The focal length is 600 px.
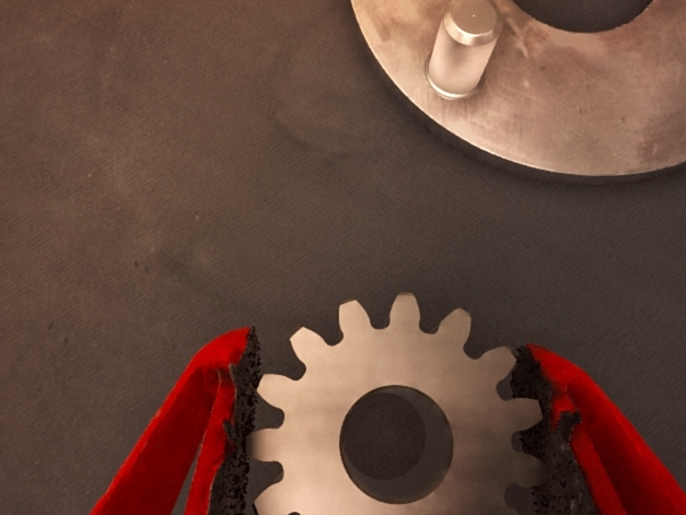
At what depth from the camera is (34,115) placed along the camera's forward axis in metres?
0.172

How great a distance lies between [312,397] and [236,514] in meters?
0.018

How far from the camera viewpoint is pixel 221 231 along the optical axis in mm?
165

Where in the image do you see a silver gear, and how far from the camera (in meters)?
(455,461), 0.081 meters

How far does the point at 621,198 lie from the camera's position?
0.168 meters

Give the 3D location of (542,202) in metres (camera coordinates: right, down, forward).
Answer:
(0.056, -0.015, 0.167)

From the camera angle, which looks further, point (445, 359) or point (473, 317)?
point (473, 317)

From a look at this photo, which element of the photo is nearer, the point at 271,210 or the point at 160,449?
the point at 160,449

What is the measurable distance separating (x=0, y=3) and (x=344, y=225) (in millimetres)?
126

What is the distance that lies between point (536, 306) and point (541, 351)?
6.7cm

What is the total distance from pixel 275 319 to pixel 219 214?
0.034 meters

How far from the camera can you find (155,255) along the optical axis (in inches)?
6.42

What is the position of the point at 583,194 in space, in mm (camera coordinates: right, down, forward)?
(68, -18, 168)

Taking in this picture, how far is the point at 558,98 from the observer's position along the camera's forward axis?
0.165 meters

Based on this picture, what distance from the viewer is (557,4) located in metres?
0.182

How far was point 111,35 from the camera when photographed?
0.179 m

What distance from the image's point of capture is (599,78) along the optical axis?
0.167 metres
